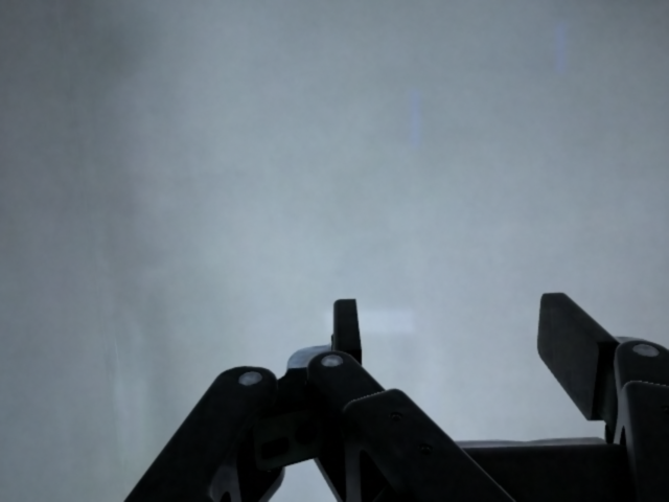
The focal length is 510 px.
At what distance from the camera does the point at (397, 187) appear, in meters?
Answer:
0.659 m
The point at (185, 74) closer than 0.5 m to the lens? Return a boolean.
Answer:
false
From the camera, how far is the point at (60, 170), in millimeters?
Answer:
763 mm
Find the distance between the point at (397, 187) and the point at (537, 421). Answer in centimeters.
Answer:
34.8 cm
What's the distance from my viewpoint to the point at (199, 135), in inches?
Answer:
29.1 in
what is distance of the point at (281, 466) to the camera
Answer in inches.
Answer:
4.5 in
